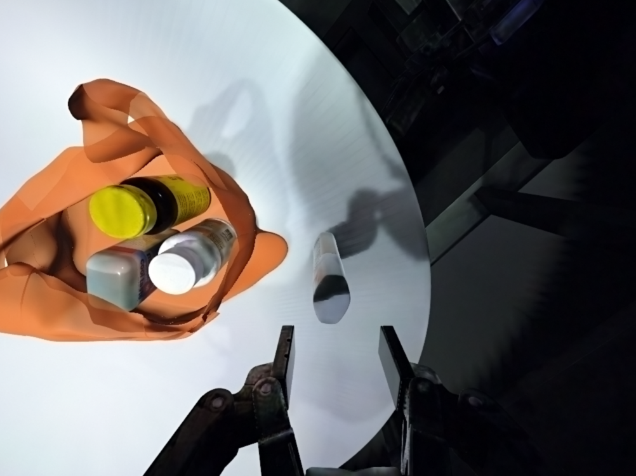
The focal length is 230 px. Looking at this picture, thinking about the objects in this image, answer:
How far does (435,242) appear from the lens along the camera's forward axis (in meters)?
1.434

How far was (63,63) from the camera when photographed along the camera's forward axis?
23.6cm

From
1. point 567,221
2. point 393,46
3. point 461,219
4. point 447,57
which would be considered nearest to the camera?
point 447,57

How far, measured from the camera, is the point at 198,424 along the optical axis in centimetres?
8.5

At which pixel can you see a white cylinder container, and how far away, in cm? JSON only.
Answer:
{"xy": [322, 246], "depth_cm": 24.3}

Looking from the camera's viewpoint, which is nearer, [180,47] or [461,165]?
[180,47]

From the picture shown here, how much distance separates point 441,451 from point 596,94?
1.368 ft

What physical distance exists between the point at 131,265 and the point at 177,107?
17.0cm

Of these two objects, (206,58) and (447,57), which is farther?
(447,57)

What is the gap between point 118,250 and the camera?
21.4 cm

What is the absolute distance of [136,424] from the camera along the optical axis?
392 mm

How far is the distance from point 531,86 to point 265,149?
31.1 cm

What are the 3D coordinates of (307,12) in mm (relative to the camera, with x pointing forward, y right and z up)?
(1060, -48, 1029)

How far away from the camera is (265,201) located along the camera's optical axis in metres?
0.281

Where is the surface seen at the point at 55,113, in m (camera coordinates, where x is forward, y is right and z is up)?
(0.250, -0.280, 0.133)

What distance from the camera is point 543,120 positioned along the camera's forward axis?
0.906 ft

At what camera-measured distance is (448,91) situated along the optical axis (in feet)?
3.500

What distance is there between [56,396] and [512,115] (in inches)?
30.16
